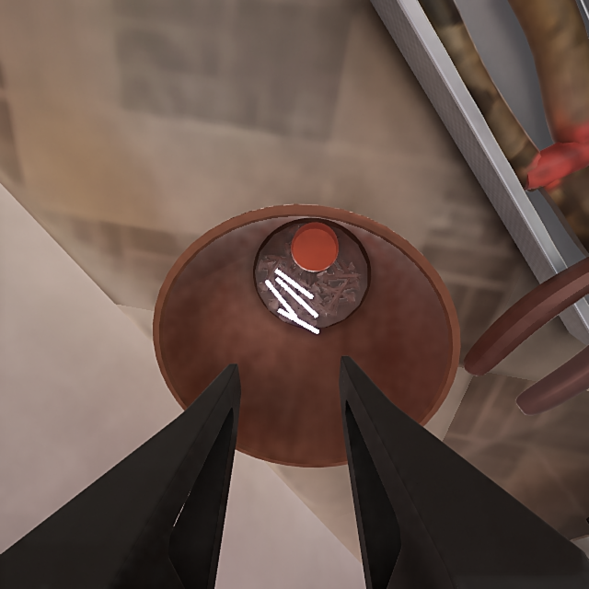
**Question:** Could you estimate how far the orange cap seen at (306, 248) is from the camera? Tell me briefly.
**Answer:** Depth: 190 millimeters.

**Question:** Please determine whether the spot at pixel (226, 282) is closer to the camera than the spot at pixel (367, 393). Write 1 for yes and 0 for no.
**Answer:** 0

**Question:** Work out how much farther the tin snips seen at (530, 307) lies from the camera than the spot at pixel (383, 550) does. Tell me briefly.
**Answer:** 89 millimeters behind.

**Question:** I need to know if the spot at pixel (360, 340) is closer than 100 millimeters to the camera. Write 1 for yes and 0 for no.
**Answer:** 0

**Question:** So how far away from us is the spot at pixel (542, 242) in this picture? Tell me briefly.
**Answer:** Looks like 172 millimeters.

**Question:** Give me the direct distance from the spot at pixel (360, 340) to the orange cap seen at (306, 248). Tell me briefly.
**Answer:** roughly 69 millimeters

**Question:** distance from camera to the spot at pixel (403, 296)? Tell me briefly.
**Answer:** Close to 165 millimeters.

